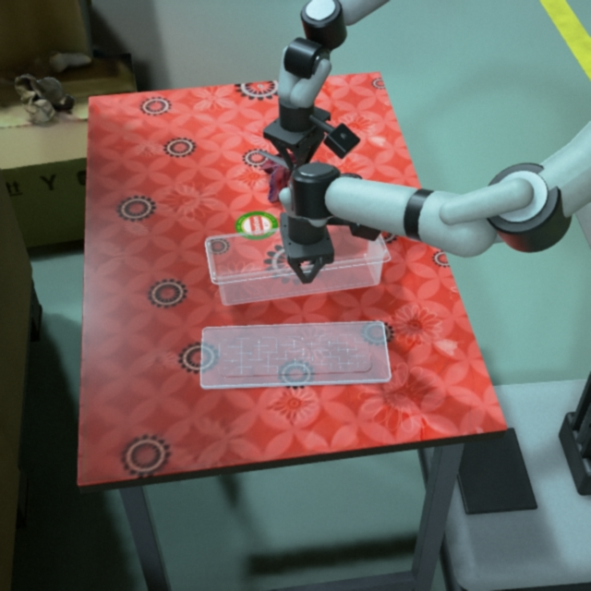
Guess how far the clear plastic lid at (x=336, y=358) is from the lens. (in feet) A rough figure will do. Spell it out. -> five feet
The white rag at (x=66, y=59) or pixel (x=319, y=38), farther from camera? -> the white rag at (x=66, y=59)
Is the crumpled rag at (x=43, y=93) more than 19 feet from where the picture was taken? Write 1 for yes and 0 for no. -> 0
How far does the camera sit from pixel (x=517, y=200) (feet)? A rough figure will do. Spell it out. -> three feet
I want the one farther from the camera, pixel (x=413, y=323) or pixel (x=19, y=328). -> pixel (x=19, y=328)
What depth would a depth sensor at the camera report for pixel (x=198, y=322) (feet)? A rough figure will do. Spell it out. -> five feet
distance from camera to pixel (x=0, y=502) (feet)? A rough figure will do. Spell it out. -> six feet
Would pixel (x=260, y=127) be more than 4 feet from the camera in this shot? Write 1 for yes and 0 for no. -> 1
